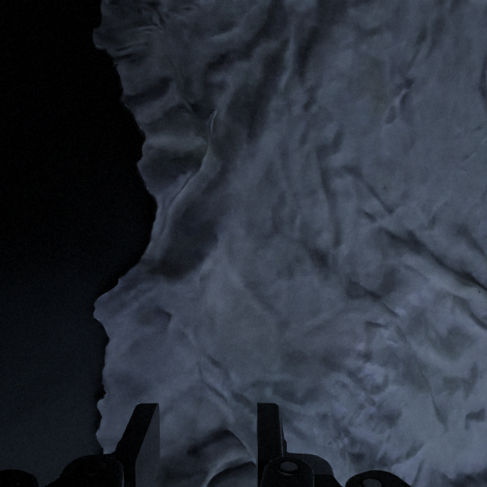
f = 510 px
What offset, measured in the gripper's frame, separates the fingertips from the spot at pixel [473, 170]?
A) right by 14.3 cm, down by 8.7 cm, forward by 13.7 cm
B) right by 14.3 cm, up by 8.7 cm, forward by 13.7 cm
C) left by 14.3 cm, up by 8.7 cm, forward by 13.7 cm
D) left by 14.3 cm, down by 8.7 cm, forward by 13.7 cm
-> B) right by 14.3 cm, up by 8.7 cm, forward by 13.7 cm
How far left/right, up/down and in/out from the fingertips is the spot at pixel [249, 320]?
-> right by 1.4 cm, up by 1.6 cm, forward by 7.6 cm
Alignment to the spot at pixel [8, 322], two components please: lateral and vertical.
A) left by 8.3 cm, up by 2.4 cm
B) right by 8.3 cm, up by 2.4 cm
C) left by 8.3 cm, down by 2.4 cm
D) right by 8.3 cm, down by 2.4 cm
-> A) left by 8.3 cm, up by 2.4 cm
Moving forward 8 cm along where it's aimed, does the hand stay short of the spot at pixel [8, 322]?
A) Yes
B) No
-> B) No
